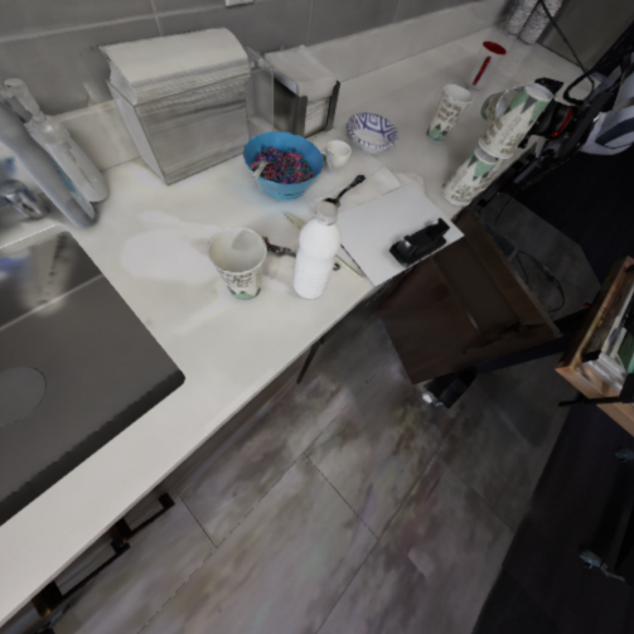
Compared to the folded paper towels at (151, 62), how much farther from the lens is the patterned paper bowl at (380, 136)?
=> Approximately 13.1 in
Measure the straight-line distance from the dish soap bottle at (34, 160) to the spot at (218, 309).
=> Approximately 13.4 in
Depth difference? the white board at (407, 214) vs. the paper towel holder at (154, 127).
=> Approximately 6.5 in
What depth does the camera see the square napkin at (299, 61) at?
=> Approximately 24.3 in
